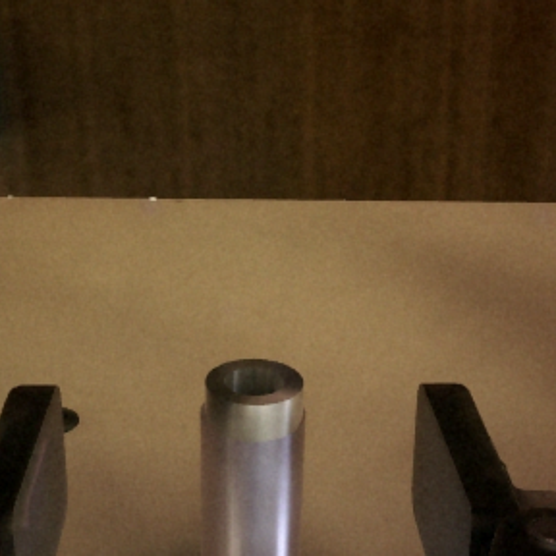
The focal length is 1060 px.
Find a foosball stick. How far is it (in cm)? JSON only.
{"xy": [242, 468], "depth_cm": 15.3}
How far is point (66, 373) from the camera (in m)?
0.279
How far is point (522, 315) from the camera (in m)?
0.315
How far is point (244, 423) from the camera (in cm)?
14.9
